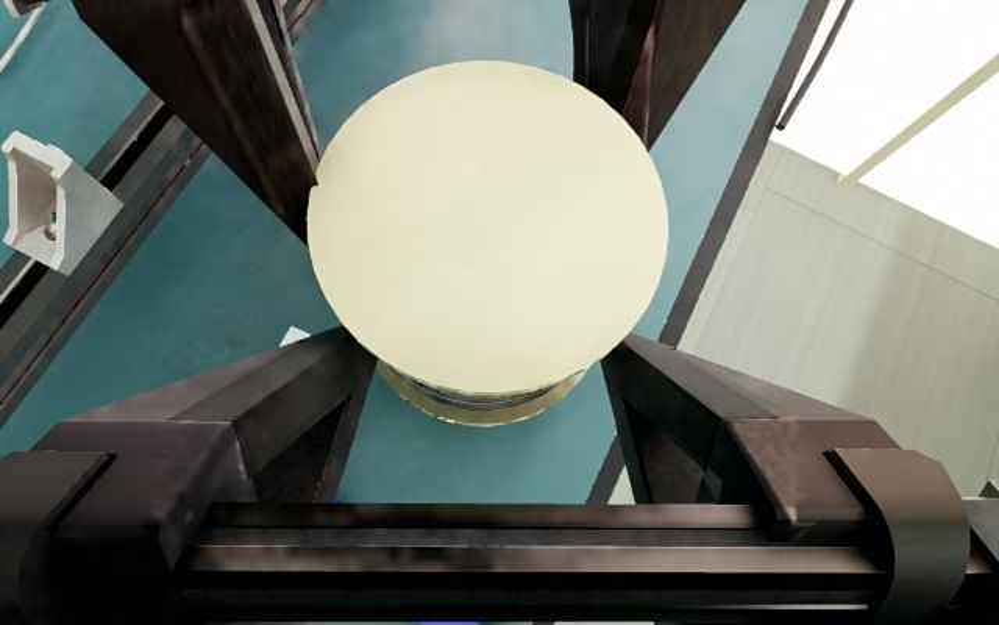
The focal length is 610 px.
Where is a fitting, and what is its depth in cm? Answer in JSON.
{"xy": [64, 202], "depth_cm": 17.6}
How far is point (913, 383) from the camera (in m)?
1.016
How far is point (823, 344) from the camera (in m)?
1.024
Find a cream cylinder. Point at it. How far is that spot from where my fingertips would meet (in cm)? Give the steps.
Where the fingertips would meet: pixel (485, 337), depth ~ 16.1 cm
Cream cylinder: pixel (476, 180), depth ~ 13.8 cm
Ahead = object depth - fingertip depth = 13.8 - 16.1 = -2.3 cm
Right of the fingertips ~ -0.1 cm
Down from the fingertips ~ -3.6 cm
Distance = sqrt(ahead**2 + right**2 + down**2) = sqrt((-2.3)**2 + (-0.1)**2 + (-3.6)**2) = 4.3 cm
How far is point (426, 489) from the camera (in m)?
0.216
